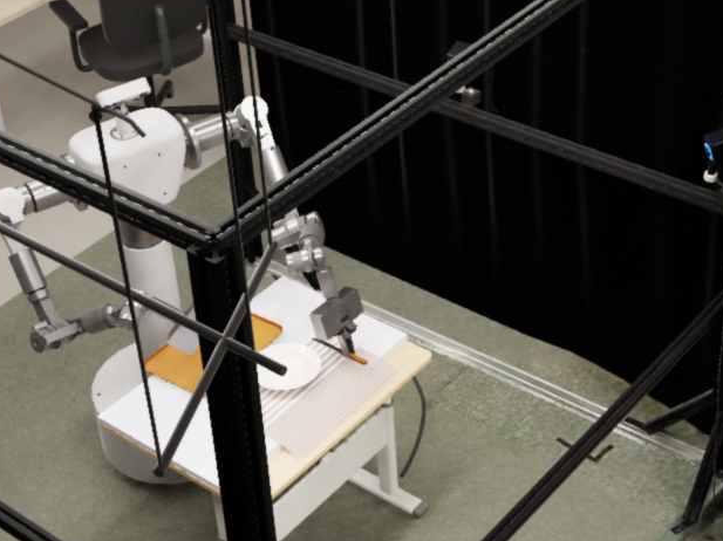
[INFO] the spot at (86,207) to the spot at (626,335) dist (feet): 6
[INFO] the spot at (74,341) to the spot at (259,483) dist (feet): 10
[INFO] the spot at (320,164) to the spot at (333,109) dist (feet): 10
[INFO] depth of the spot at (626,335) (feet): 18
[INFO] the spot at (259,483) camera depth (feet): 9
